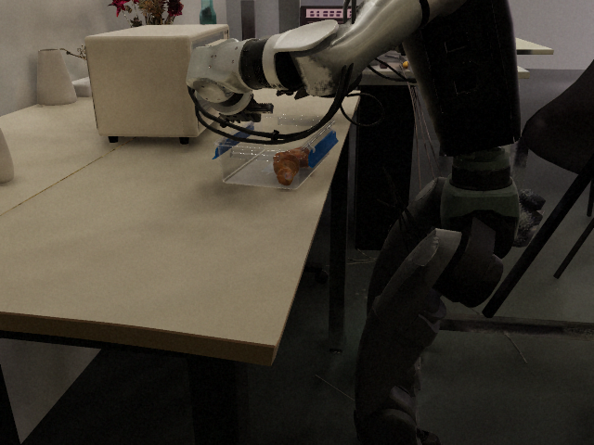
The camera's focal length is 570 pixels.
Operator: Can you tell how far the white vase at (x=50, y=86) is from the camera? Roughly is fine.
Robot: Estimated at 133 centimetres.
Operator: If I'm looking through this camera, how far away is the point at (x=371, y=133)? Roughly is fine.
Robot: Maybe 222 centimetres.
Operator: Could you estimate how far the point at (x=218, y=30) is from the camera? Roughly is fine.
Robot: Its depth is about 112 centimetres.
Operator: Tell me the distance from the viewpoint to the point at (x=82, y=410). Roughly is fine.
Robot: The depth is 151 centimetres.
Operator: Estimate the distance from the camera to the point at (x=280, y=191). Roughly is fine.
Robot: It's about 78 centimetres away.
